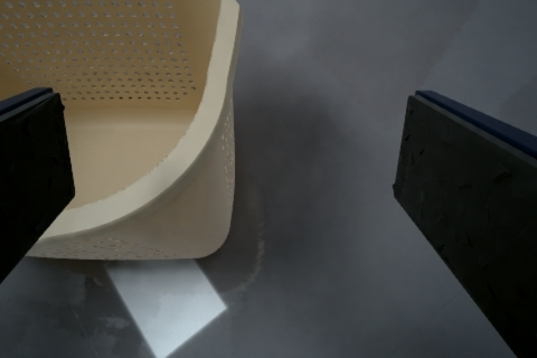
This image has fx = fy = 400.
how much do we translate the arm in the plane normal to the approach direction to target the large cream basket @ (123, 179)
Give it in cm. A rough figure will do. left 14, down 17
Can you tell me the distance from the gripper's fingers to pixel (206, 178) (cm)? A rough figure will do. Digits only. 11
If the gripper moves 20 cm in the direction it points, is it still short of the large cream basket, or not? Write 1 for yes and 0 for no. 1
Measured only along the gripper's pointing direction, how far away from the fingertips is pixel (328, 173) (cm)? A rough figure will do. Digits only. 34
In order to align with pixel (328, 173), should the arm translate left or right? right
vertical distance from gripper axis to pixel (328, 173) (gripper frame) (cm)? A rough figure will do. down 16
